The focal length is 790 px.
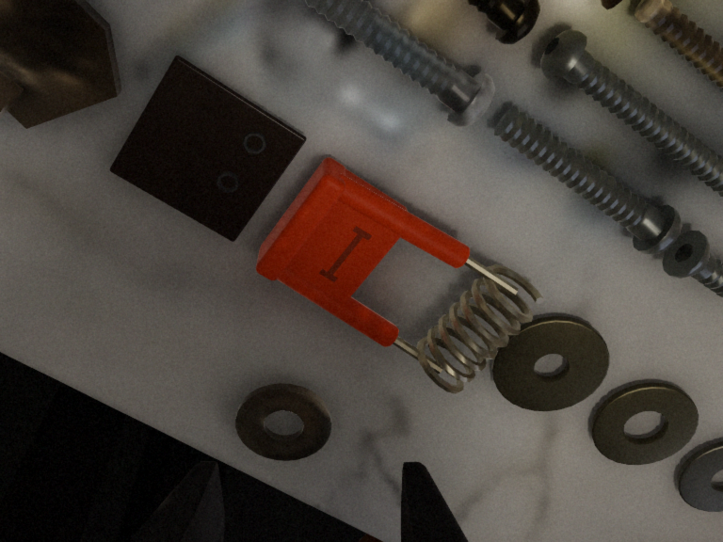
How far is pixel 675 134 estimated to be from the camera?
0.115 meters

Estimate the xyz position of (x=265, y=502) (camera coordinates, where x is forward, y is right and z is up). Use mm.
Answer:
(859, -105, -252)

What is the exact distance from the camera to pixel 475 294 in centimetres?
12.8

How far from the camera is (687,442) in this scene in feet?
0.498

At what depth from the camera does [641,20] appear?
10.8 cm

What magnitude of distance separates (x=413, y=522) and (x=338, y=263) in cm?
4.2

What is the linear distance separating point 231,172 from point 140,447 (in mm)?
752

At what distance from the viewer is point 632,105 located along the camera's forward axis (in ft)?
0.370

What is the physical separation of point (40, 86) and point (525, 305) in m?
0.083

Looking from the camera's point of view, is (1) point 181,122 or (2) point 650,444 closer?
(1) point 181,122

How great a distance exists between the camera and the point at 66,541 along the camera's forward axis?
1.723 ft

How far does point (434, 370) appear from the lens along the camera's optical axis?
0.136m

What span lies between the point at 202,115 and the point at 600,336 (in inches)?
3.04

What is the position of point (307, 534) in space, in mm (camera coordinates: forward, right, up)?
(887, -61, -297)

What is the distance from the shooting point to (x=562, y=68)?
10.8 centimetres

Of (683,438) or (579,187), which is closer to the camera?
(579,187)

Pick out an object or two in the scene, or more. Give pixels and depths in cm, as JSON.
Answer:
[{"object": "dark square plate", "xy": [214, 171], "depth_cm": 12.2}, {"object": "long grey bolt", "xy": [638, 111], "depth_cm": 11.3}, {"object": "washer", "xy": [277, 447], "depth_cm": 15.2}]

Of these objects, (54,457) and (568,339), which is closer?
(568,339)
